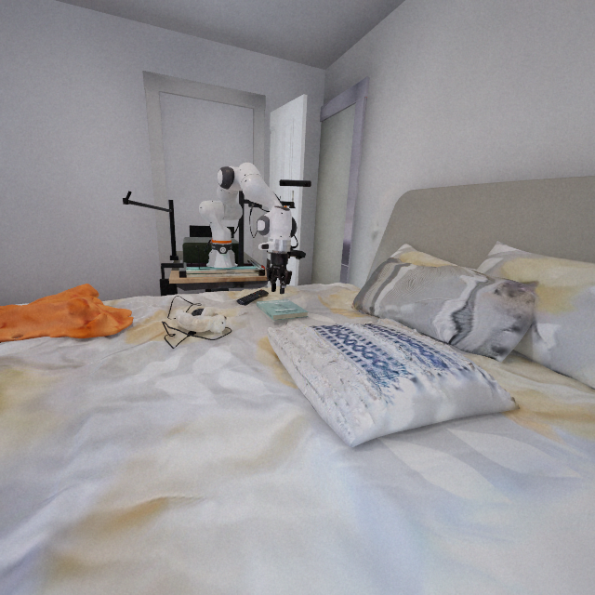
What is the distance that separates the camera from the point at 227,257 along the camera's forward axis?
1789mm

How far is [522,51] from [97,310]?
2108 mm

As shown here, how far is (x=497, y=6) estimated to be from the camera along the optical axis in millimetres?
1422

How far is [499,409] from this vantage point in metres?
0.687

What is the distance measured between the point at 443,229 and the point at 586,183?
590mm

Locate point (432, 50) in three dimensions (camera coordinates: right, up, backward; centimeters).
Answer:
(81.9, 149.4, -177.7)

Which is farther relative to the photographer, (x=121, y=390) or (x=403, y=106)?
(x=403, y=106)

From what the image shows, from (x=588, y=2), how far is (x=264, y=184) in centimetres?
142.1

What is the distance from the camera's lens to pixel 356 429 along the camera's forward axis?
0.538 meters

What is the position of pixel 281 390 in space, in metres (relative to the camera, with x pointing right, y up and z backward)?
(-0.042, -0.238, -0.757)

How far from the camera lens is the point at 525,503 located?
1.511 feet

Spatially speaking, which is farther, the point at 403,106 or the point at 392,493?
the point at 403,106

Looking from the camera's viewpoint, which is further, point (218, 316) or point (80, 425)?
point (218, 316)

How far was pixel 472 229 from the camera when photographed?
4.782 feet

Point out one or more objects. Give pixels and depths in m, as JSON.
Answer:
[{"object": "teal book", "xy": [276, 310], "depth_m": 1.233}, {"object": "grey patterned cushion", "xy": [480, 328], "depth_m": 0.988}, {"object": "orange cloth", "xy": [82, 312], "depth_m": 1.003}]

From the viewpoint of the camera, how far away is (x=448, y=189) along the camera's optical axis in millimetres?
1650

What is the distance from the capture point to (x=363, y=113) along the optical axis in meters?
2.402

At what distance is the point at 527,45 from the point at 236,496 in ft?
6.643
